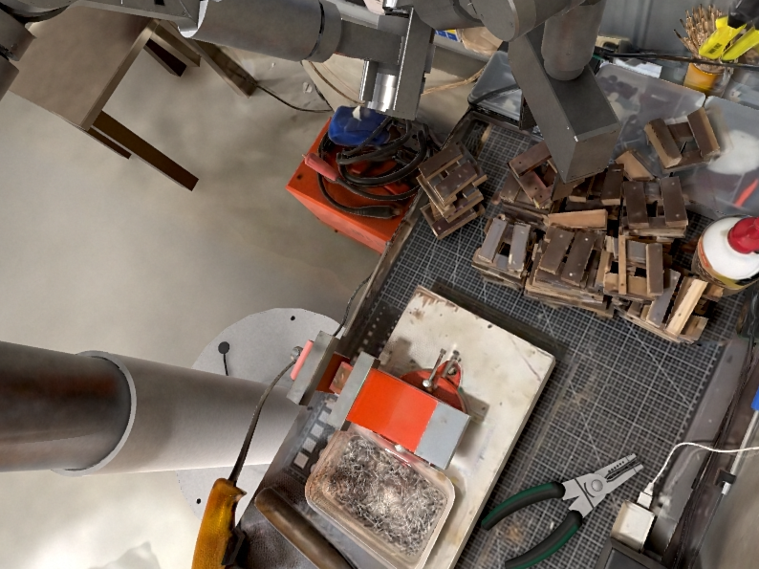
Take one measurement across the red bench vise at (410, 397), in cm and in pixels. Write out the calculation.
True span ≈ 14.2 cm
Opposite edges: (349, 373), (469, 420)
Span in pixels = √((469 − 349)² + (420 − 373)²) = 129 px
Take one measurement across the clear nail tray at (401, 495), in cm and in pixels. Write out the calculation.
True span ≈ 16.4 cm
Opposite edges: (317, 462), (438, 534)
Span in pixels = √((438 − 317)² + (534 − 462)²) = 141 px
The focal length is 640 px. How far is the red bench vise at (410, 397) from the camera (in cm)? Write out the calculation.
Distance from the camera = focal length × true span / span in pixels = 640 × 14.2 / 129 = 70.4 cm
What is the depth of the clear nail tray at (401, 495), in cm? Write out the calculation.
Distance from the camera = focal length × true span / span in pixels = 640 × 16.4 / 141 = 74.4 cm
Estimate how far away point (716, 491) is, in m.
0.754
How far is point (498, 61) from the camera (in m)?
0.960
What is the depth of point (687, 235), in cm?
85.4
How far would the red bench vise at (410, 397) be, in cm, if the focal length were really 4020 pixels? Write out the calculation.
Distance from the camera = focal length × true span / span in pixels = 4020 × 14.2 / 129 = 442.5 cm
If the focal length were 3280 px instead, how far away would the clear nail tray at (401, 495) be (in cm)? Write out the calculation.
Distance from the camera = focal length × true span / span in pixels = 3280 × 16.4 / 141 = 381.5 cm
